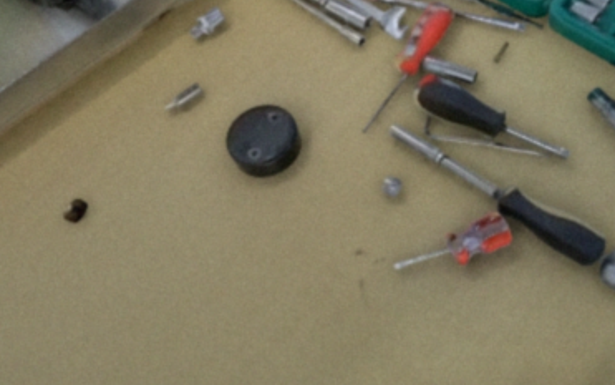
Distance of the black handled screwdriver near (562,231) from the lens (mm)? Number only. Answer: 435
Find the depth of the black handled driver near (446,95). Report lengths in mm. Number only. Answer: 505
What's the z-distance of pixel (289,156) from the camera (mm)? Number only. Answer: 534
Is the gap between the camera and pixel (431,145) smaller than 1200 mm? Answer: Yes
Camera-to-pixel (244,120) range (mm)? Number only. Answer: 551
Depth estimate for pixel (609,276), please. Report lengths in mm. Number only. Answer: 424
Quick check: how far is pixel (358,14) from the black handled screwdriver near (562,231) (mm)? Number only. Answer: 277
From this vantage point, how far off is pixel (257,112) (mm)? Number only. Answer: 552
